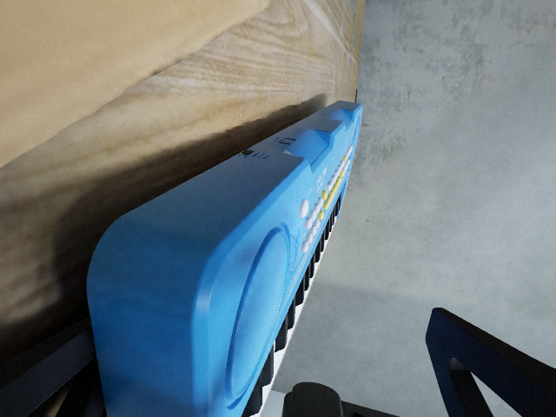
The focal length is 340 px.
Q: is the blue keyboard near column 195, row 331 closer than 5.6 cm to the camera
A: no
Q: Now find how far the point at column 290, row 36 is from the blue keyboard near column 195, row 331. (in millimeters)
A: 262 mm
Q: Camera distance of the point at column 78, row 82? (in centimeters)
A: 7.8 cm
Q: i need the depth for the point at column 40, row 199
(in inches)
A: 3.4 in
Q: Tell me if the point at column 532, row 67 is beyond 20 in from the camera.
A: yes
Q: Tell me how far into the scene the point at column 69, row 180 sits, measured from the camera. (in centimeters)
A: 9.3 cm
